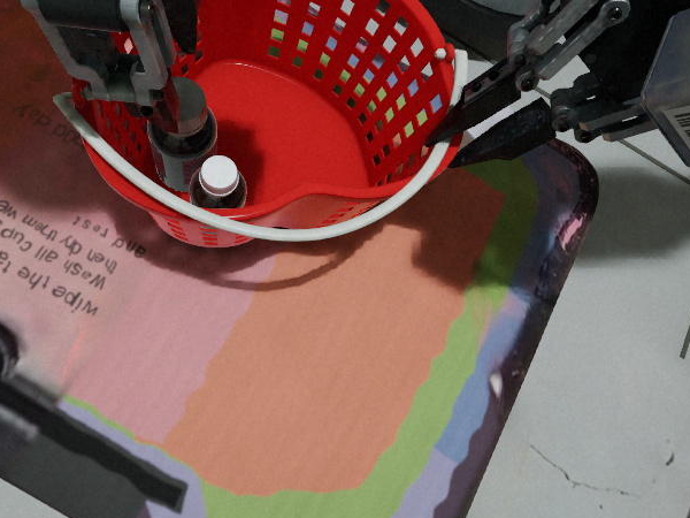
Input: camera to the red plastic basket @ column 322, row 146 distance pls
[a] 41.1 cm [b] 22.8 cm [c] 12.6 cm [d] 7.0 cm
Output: [a]
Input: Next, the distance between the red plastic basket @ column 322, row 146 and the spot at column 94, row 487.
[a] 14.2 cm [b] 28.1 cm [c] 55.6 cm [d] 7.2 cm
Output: [b]
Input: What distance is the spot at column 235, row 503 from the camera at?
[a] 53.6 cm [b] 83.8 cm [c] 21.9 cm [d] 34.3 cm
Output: [d]
